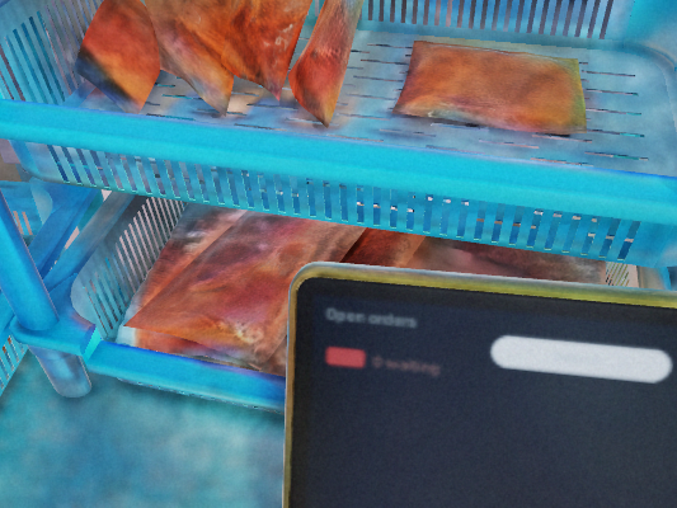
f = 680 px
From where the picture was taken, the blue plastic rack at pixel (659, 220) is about 18.7cm away.
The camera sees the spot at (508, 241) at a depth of 22.9cm.
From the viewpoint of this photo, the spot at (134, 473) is 32.3cm away.
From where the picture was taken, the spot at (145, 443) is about 33.4cm away.
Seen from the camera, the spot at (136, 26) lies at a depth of 29.0cm.
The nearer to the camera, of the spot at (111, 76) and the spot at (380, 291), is the spot at (380, 291).
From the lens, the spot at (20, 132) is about 22.1cm away.
